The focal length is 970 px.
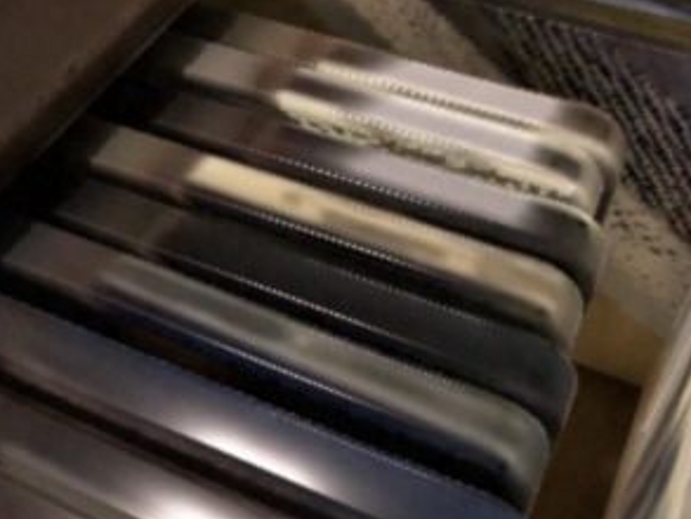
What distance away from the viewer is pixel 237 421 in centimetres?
10.3

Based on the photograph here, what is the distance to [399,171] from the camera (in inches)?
5.14

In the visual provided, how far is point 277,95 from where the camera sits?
0.14 metres

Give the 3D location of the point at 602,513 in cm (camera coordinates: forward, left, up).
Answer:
(17.7, -4.4, -4.4)

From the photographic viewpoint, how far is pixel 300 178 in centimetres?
13.1

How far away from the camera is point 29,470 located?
10.3 centimetres

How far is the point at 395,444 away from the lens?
0.11 meters

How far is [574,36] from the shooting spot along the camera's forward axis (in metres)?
0.14

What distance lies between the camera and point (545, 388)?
11.0 cm

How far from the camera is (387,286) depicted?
11.7 centimetres
